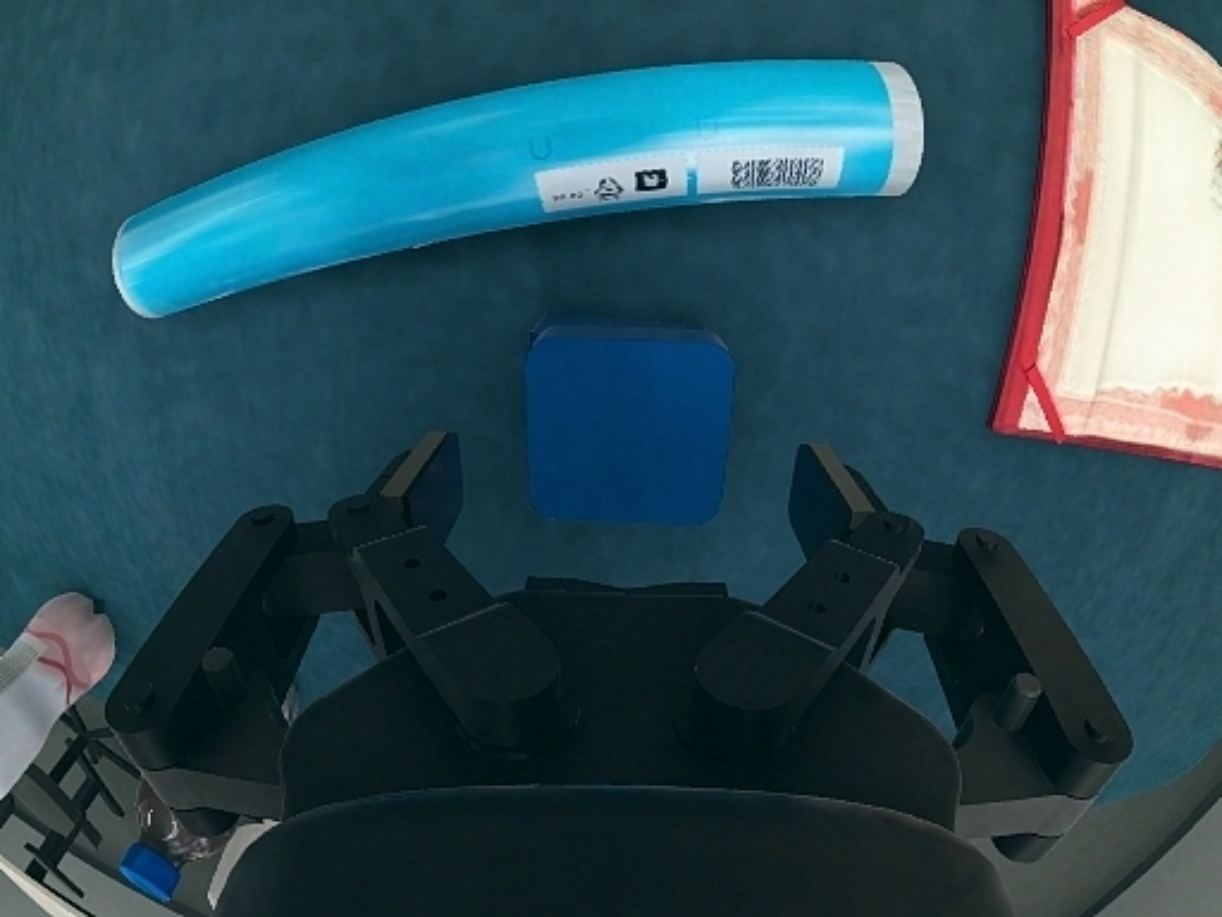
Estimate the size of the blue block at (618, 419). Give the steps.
True size: about 6.2 cm
Opposite edges: (525, 414), (730, 425)
Size in the image = sqrt((730 - 525)^2 + (425 - 414)^2) = 205 px
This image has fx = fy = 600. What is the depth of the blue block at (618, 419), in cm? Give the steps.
Depth = focal length * true size / size in the image = 600 * 6.2 / 205 = 18.1 cm
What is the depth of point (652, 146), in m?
0.16
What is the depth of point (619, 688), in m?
0.07
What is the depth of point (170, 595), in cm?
29.7
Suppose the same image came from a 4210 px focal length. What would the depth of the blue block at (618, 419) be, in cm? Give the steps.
Depth = focal length * true size / size in the image = 4210 * 6.2 / 205 = 127.3 cm
